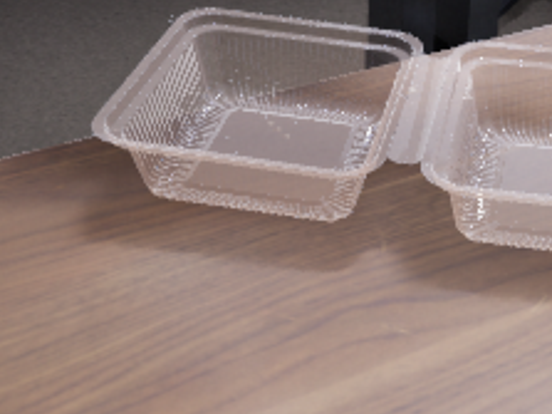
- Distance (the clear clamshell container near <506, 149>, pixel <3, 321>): 252 mm
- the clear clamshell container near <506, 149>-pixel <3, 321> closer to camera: pixel <3, 321>
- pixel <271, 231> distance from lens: 437 mm
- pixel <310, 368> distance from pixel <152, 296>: 80 mm
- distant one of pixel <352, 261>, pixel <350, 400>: pixel <352, 261>
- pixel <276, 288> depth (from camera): 405 mm
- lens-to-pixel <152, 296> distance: 406 mm
